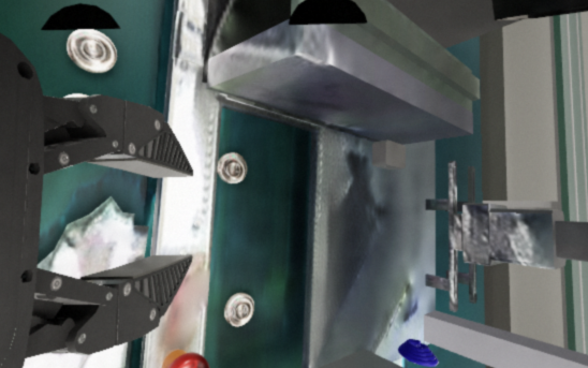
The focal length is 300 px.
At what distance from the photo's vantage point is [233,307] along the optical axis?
332 millimetres

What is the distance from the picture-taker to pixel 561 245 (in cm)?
33.8

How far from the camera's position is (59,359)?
0.714 feet

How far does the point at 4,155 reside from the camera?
0.063m

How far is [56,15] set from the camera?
0.021 m

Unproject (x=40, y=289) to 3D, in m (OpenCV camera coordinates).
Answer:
(-0.073, 0.030, 0.086)

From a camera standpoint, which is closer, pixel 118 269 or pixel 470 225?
pixel 118 269

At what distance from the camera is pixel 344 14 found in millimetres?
22

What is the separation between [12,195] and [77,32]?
9.79 inches

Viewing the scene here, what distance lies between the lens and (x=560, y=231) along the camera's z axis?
0.340 m

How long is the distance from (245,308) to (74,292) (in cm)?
26.6

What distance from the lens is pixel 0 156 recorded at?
0.202ft

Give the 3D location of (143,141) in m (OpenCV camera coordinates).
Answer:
(-0.072, -0.021, 0.143)

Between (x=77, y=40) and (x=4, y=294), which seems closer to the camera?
(x=4, y=294)

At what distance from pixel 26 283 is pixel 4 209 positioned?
0.018 meters

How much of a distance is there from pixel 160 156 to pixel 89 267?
0.436ft

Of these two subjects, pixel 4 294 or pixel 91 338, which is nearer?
pixel 4 294
